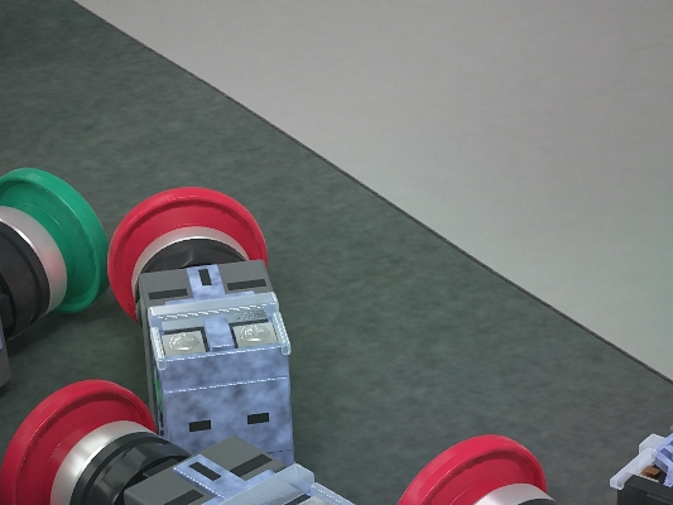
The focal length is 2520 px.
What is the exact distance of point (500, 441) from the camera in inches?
19.82

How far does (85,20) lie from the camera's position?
809 mm

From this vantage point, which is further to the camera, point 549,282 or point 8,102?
point 549,282

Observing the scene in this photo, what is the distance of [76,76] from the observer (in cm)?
76.9

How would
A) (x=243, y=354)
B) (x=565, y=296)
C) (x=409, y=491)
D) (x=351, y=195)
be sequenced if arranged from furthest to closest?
(x=565, y=296) → (x=351, y=195) → (x=243, y=354) → (x=409, y=491)

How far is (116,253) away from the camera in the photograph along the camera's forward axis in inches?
23.89

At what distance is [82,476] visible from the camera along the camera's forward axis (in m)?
0.513

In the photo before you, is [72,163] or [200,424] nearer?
[200,424]

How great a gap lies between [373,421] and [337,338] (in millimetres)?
40

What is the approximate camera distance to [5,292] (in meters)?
0.601

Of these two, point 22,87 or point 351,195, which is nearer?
point 351,195

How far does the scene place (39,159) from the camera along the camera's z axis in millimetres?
718

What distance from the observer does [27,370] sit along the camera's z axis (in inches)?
24.14

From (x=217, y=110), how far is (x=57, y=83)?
56mm

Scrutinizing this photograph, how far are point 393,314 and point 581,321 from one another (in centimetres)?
150.0

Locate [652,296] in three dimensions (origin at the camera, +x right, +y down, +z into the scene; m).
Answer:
(0.270, 0.037, 2.150)

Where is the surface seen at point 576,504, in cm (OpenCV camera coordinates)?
(5.3, 5.5, 55.2)

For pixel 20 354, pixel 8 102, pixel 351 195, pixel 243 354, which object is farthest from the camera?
pixel 8 102

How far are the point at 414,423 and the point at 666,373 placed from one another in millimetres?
1475

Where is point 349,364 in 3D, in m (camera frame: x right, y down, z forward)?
(0.003, 0.027, 0.610)

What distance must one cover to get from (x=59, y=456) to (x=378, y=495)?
7.7 centimetres

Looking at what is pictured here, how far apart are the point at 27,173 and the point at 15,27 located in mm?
198

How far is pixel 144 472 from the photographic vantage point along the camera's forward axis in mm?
507
